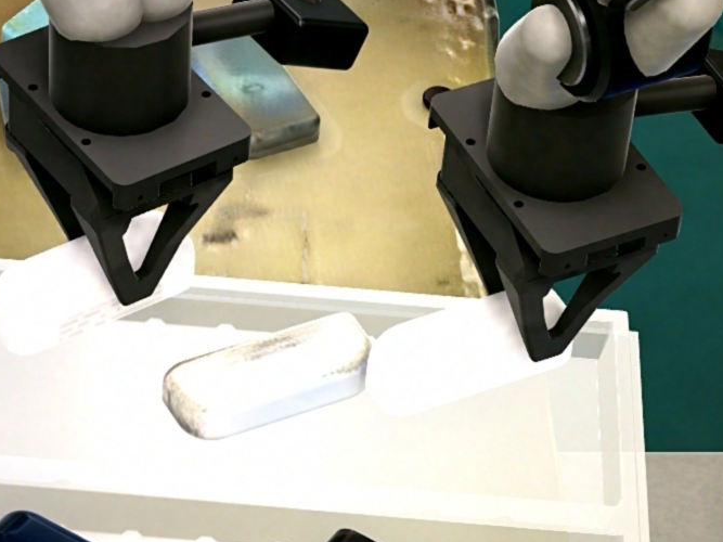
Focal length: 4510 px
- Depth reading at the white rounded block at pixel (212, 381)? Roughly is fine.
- I'd estimate 6 feet.
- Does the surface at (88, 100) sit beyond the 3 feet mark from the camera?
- Yes.
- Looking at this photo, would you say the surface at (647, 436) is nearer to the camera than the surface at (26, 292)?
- No.
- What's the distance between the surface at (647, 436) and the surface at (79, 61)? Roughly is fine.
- Just about 4 feet.
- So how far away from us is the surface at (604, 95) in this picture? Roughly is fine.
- The camera is 6 feet from the surface at (604, 95).
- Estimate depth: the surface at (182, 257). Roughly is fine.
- It's 6 feet away.
